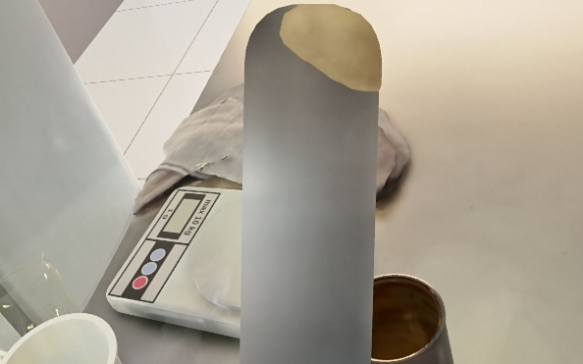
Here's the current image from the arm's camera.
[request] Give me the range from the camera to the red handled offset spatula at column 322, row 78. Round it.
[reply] 14 cm.
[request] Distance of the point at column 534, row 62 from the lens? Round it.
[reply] 75 cm.
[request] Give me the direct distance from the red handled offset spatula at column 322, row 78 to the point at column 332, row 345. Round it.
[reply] 6 cm.
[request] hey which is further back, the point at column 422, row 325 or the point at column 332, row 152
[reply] The point at column 422, row 325.
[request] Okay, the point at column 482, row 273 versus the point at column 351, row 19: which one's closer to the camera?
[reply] The point at column 351, row 19.
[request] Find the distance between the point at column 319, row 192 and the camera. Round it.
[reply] 14 cm.
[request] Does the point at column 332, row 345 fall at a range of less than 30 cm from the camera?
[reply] Yep.
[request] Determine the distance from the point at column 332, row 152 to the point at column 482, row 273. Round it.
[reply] 45 cm.
